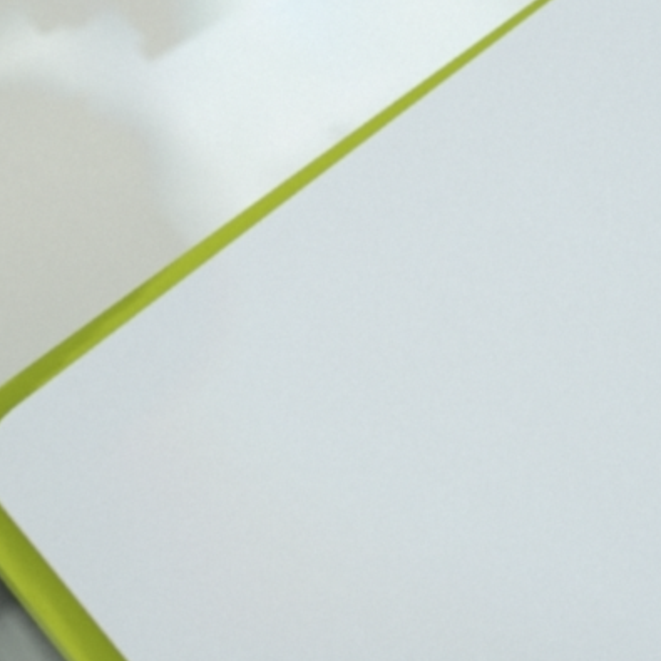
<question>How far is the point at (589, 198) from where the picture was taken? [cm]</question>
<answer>75.0 cm.</answer>
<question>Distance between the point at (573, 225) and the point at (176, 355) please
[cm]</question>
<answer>12.3 cm.</answer>
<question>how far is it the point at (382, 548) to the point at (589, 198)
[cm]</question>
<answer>12.8 cm.</answer>
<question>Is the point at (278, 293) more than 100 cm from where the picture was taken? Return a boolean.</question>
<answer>False</answer>
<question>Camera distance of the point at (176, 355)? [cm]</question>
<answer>72.6 cm.</answer>
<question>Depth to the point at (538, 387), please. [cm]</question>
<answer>72.0 cm.</answer>
